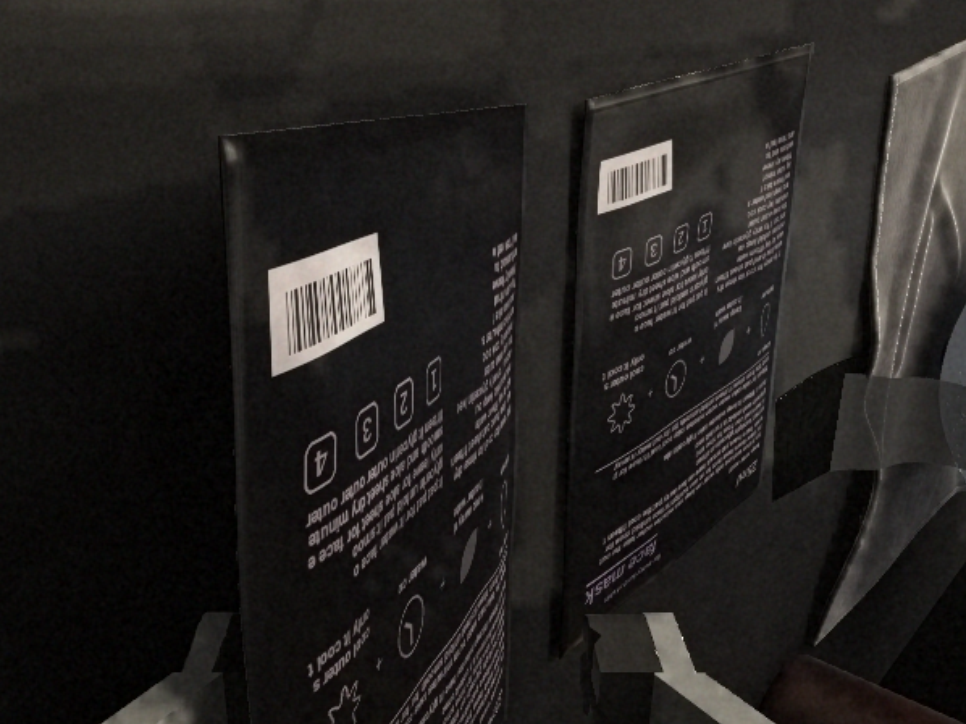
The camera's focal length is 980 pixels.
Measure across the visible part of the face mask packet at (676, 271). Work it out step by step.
True span ~ 17.3 cm
Endpoints: (638, 591), (700, 71)
Span in pixels = sqrt((700 - 638)**2 + (591 - 71)**2) = 524 px
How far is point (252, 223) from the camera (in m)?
0.121
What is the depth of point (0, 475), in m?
0.158
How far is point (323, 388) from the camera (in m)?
0.142
